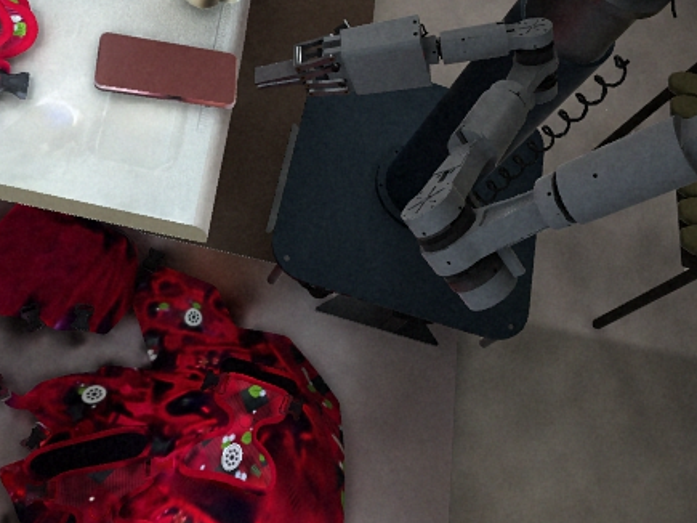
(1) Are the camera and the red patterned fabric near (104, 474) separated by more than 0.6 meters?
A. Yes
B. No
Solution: A. Yes
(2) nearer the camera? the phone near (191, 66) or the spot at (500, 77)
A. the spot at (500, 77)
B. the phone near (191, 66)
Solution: B. the phone near (191, 66)
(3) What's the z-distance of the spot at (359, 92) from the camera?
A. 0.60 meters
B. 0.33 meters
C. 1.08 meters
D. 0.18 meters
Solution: C. 1.08 meters
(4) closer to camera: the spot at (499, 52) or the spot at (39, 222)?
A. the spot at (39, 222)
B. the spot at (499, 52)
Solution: B. the spot at (499, 52)
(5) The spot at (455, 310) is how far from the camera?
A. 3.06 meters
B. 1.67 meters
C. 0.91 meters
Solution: B. 1.67 meters
